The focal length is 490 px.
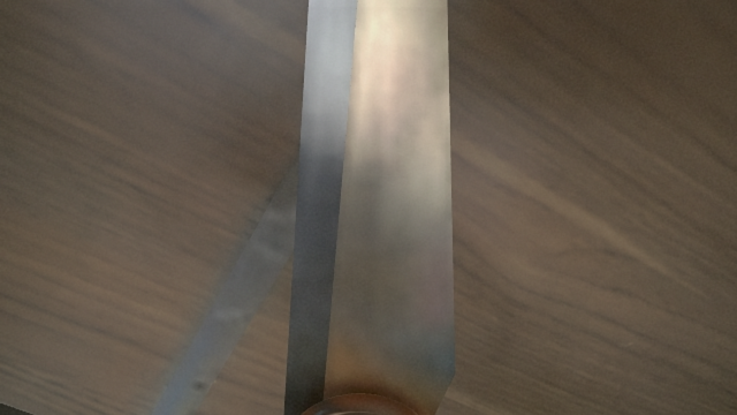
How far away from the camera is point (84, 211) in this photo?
194 millimetres

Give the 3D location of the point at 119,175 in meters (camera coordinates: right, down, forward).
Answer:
(-0.096, -0.012, 0.188)

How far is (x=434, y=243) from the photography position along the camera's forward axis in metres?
0.06

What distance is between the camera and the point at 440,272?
0.208 feet

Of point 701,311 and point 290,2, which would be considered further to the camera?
point 701,311

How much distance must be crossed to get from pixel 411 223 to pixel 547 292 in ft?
0.58

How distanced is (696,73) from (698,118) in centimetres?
1.8

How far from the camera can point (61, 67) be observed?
6.73 inches

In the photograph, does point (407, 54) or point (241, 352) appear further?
point (241, 352)

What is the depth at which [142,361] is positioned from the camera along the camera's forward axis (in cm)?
22.7

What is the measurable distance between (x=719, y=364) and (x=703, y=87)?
0.14 meters

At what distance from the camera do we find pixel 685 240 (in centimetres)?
20.6

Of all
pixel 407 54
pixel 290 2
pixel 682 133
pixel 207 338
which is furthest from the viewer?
pixel 207 338

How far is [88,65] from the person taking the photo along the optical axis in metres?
0.17

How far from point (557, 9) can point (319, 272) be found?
145 mm

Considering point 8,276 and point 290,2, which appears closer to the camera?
point 290,2

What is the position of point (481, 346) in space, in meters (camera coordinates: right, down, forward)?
(0.053, 0.065, 0.228)

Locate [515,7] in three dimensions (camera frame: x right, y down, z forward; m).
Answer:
(0.050, -0.068, 0.166)

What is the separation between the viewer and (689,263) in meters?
0.21

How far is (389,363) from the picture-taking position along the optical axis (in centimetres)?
7.0

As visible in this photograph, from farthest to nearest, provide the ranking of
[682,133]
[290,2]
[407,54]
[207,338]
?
[207,338], [682,133], [290,2], [407,54]

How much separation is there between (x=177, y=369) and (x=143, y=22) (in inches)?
6.04

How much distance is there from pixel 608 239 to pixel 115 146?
20.1cm
